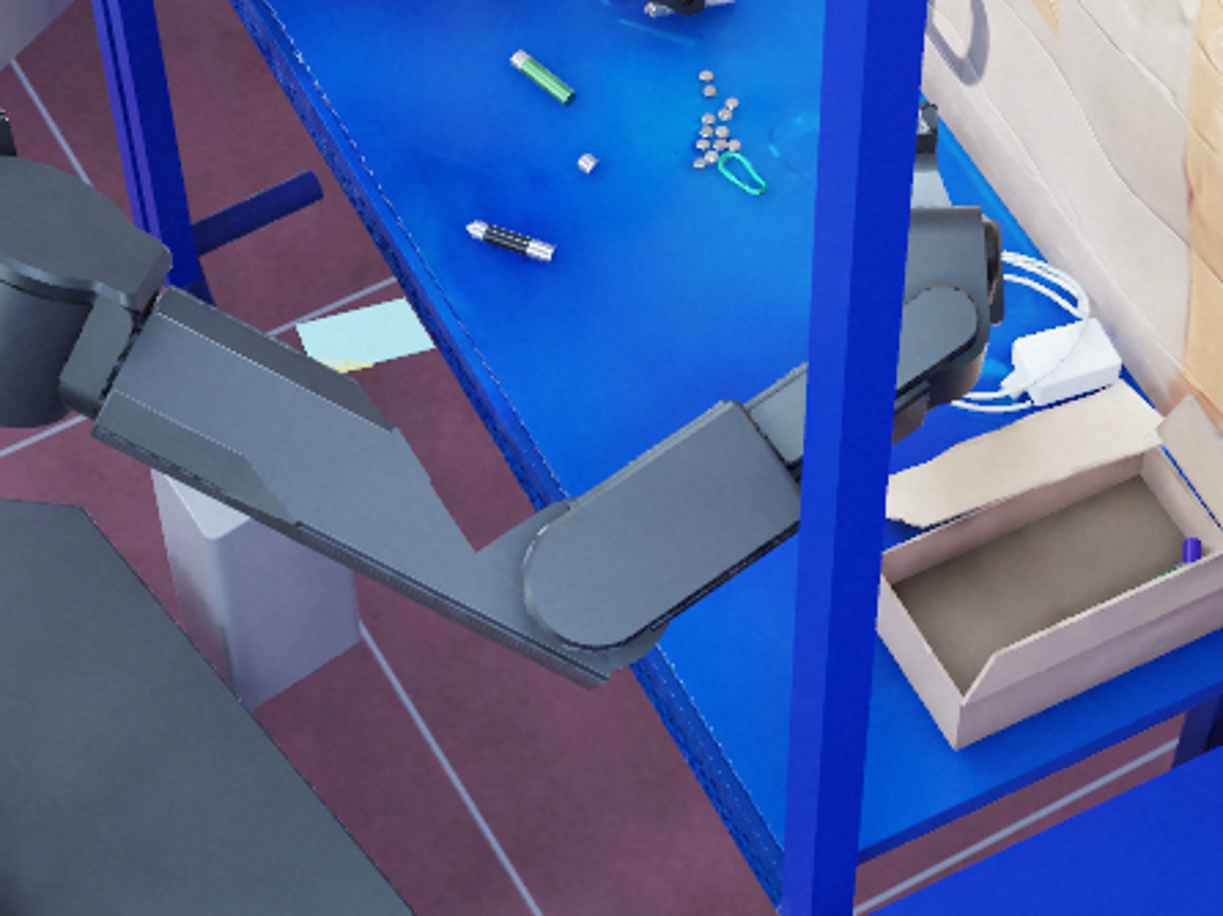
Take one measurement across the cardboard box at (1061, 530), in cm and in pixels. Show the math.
Real span ~ 17.9 cm
Opposite edges: (1011, 422), (1126, 671)
Span in pixels = sqrt((1126 - 1011)**2 + (671 - 422)**2) = 274 px
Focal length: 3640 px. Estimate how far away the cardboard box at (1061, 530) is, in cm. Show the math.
Distance from the camera = focal length * real span / span in pixels = 3640 * 17.9 / 274 = 237.8 cm
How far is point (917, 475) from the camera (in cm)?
233.5
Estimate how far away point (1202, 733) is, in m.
2.513
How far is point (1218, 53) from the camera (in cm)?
216.5
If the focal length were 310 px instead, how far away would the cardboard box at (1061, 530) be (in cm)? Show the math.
Distance from the camera = focal length * real span / span in pixels = 310 * 17.9 / 274 = 20.3 cm
